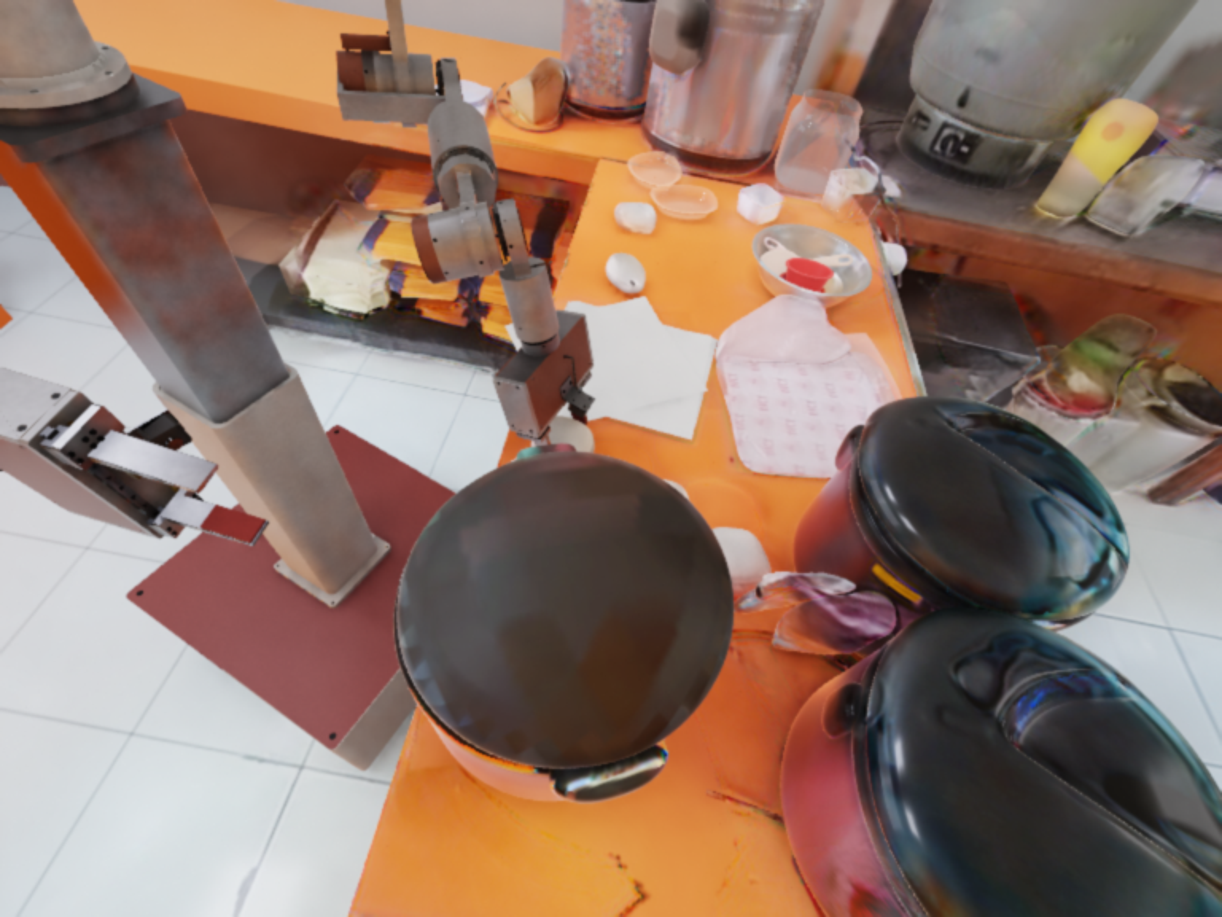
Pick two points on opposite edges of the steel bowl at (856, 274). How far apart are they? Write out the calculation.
Real size ≈ 23.0 cm
Edge pixels: (752, 250), (869, 280)
Size in the image = √((869 - 752)² + (280 - 250)²) = 121 px
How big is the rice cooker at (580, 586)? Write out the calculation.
Real size ≈ 27.8 cm
Edge pixels: (469, 771), (649, 473)
Size in the image = √((649 - 469)² + (771 - 473)²) = 348 px
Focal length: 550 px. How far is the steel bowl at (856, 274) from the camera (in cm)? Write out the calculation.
Depth = focal length · real size / size in the image = 550 · 23.0 / 121 = 104.5 cm
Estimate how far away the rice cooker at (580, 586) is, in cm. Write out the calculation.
Depth = focal length · real size / size in the image = 550 · 27.8 / 348 = 43.9 cm
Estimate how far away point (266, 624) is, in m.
1.154
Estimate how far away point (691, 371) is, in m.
0.938
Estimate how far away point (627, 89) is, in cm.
147.5
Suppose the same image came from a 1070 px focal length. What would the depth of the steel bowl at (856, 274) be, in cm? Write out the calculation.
Depth = focal length · real size / size in the image = 1070 · 23.0 / 121 = 203.4 cm
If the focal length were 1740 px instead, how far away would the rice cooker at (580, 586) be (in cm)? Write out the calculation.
Depth = focal length · real size / size in the image = 1740 · 27.8 / 348 = 139.0 cm
